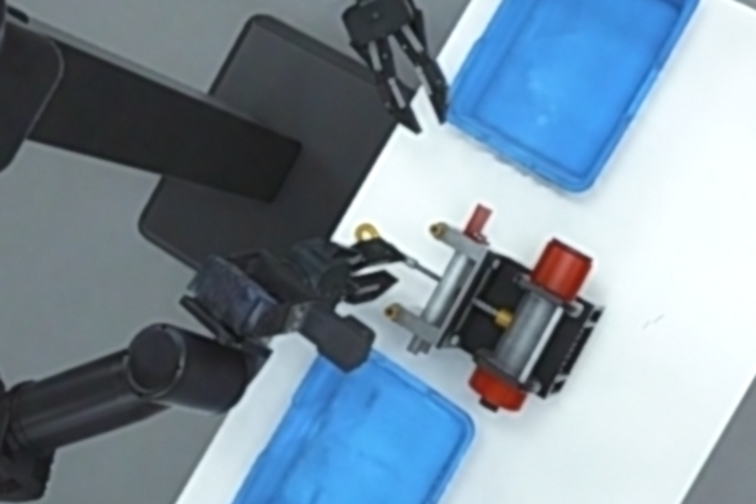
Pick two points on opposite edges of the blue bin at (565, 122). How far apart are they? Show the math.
Actual size: about 24.1 cm
Edges: (496, 8), (647, 95)
Size in pixels = sqrt((647 - 496)^2 + (95 - 8)^2) = 174 px
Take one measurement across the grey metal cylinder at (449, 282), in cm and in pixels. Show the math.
Actual size: about 9.1 cm
Edges: (428, 321), (464, 255)
Size in pixels = sqrt((464 - 428)^2 + (321 - 255)^2) = 75 px
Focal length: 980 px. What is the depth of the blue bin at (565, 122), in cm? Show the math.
Distance = focal length * actual size / size in pixels = 980 * 24.1 / 174 = 135.7 cm
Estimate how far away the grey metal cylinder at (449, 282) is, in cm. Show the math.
Distance = focal length * actual size / size in pixels = 980 * 9.1 / 75 = 118.9 cm
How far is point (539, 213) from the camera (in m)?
1.360
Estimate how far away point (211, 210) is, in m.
2.122
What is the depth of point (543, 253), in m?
1.178
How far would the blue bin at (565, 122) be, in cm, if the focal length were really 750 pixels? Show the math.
Distance = focal length * actual size / size in pixels = 750 * 24.1 / 174 = 103.9 cm
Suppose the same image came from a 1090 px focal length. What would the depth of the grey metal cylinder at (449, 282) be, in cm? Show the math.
Distance = focal length * actual size / size in pixels = 1090 * 9.1 / 75 = 132.3 cm
